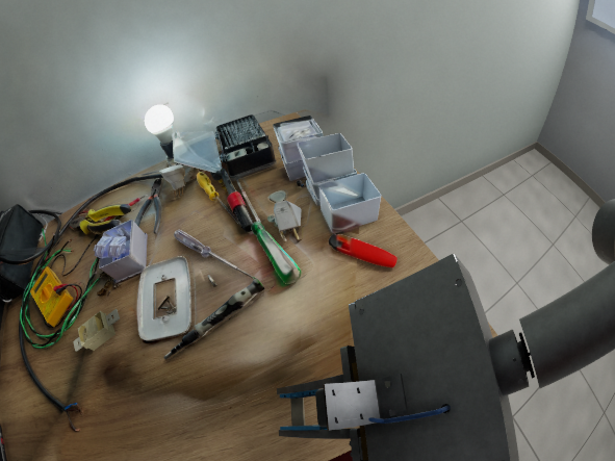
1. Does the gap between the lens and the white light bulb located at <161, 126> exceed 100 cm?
no
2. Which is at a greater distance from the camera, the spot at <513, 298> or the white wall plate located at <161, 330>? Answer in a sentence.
I'd go with the spot at <513, 298>.
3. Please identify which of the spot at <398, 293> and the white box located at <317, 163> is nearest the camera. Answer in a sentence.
The nearer one is the spot at <398, 293>.
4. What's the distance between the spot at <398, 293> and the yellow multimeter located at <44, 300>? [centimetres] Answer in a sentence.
They're about 58.7 cm apart.
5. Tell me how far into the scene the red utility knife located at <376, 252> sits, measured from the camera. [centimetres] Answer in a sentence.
It's about 36.4 cm away.
